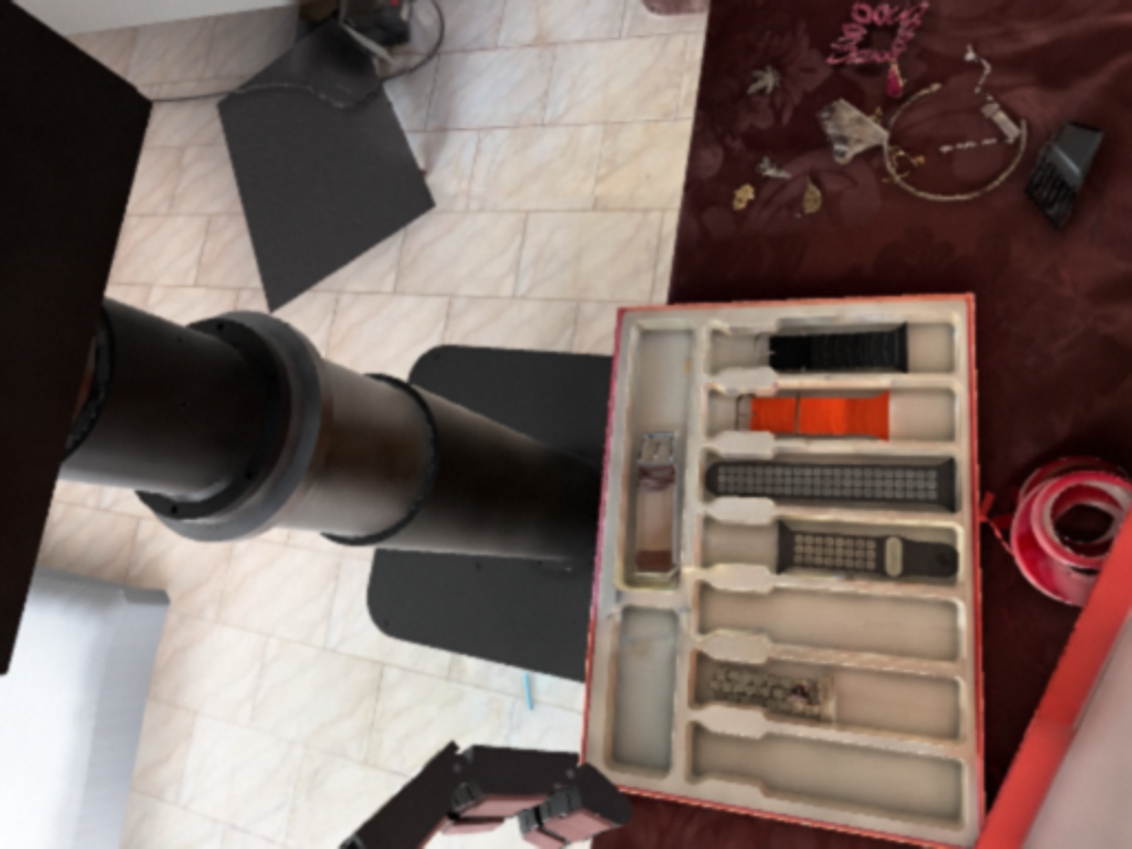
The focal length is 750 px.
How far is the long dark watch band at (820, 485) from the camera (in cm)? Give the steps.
Real size ≈ 15.2 cm
Opposite edges: (705, 485), (954, 485)
Apparent size = 954 - 705 = 249 px
Depth = focal length · real size / apparent size = 750 · 15.2 / 249 = 45.8 cm
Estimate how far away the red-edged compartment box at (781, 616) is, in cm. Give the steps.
Real size ≈ 32.3 cm
Opposite edges: (781, 300), (781, 820)
Apparent size = 820 - 300 = 520 px
Depth = focal length · real size / apparent size = 750 · 32.3 / 520 = 46.6 cm
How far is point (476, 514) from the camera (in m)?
0.796
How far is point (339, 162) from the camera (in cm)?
209.0
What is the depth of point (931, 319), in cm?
48.3
